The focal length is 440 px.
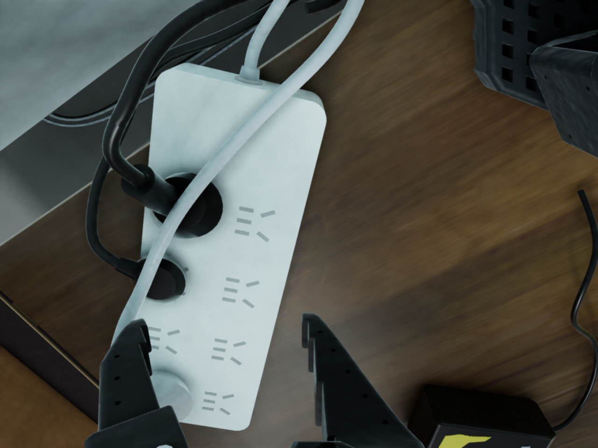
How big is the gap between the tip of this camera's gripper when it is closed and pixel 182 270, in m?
0.07

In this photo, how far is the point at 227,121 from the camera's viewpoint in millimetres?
194

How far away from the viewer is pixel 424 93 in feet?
0.71

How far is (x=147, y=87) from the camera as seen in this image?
0.93 meters

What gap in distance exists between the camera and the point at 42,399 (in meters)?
0.28

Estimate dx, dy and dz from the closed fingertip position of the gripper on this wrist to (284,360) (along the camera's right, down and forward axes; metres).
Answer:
(0.005, 0.056, 0.129)

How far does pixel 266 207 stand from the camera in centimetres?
21.1

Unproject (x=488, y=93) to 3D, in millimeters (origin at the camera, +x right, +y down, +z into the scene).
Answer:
(93, -64, 215)

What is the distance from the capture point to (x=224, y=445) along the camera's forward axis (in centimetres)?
32.3

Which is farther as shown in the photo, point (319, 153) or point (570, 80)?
point (319, 153)

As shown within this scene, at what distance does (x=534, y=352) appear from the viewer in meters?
0.29

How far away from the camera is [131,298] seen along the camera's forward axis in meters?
0.19

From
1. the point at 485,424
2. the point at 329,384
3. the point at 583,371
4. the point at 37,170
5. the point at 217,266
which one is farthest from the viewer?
the point at 37,170

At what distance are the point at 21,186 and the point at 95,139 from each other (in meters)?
0.22

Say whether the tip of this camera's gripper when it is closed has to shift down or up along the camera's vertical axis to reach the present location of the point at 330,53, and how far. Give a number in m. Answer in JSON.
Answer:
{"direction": "up", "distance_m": 0.099}

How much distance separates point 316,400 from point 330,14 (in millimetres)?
889

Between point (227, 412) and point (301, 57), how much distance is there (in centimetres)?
20.8

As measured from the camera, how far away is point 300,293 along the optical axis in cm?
26.5

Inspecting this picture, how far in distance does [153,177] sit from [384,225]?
0.13 meters

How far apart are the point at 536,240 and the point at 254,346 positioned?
0.560 feet

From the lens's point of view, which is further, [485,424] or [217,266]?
[485,424]

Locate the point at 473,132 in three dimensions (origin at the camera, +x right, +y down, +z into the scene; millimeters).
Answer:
(88, -46, 224)

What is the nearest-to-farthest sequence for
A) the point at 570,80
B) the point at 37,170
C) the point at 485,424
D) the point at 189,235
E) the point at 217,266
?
the point at 570,80 → the point at 189,235 → the point at 217,266 → the point at 485,424 → the point at 37,170

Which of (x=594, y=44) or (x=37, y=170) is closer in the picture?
(x=594, y=44)

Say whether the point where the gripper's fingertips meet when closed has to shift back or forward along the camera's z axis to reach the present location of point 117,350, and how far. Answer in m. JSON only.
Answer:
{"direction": "back", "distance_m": 0.026}

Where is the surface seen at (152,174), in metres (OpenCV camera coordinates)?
(-0.055, -0.018, 0.165)

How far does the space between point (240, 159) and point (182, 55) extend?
5.7 centimetres
